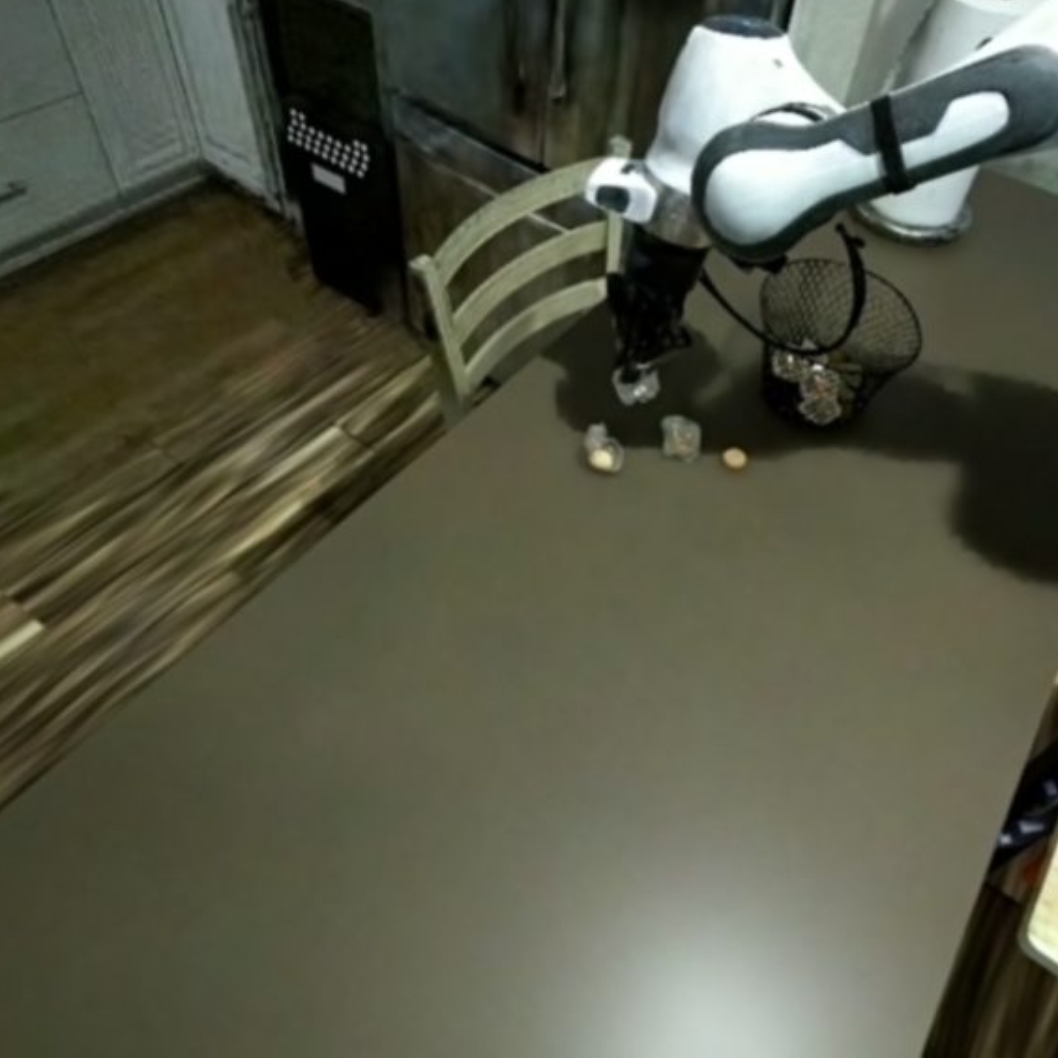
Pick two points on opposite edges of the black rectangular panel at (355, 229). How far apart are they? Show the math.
Actual size ≈ 53.5 cm
Opposite edges: (333, 112), (372, 312)
Size in pixels = √((372 − 333)² + (312 − 112)²) = 204 px
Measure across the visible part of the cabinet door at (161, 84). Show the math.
Actual size ≈ 42.6 cm
Opposite edges: (86, 101), (244, 66)
Size in pixels = √((244 − 86)² + (101 − 66)²) = 162 px
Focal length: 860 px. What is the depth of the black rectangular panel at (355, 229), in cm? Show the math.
Distance = focal length × actual size ÷ size in pixels = 860 × 53.5 ÷ 204 = 225.5 cm
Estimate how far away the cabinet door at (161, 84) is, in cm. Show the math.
Distance = focal length × actual size ÷ size in pixels = 860 × 42.6 ÷ 162 = 226.1 cm
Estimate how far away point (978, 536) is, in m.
0.90
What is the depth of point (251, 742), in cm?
68.8
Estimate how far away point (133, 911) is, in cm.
60.4
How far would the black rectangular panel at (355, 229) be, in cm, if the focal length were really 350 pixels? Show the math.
Distance = focal length × actual size ÷ size in pixels = 350 × 53.5 ÷ 204 = 91.8 cm
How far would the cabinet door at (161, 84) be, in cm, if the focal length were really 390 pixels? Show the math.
Distance = focal length × actual size ÷ size in pixels = 390 × 42.6 ÷ 162 = 102.6 cm
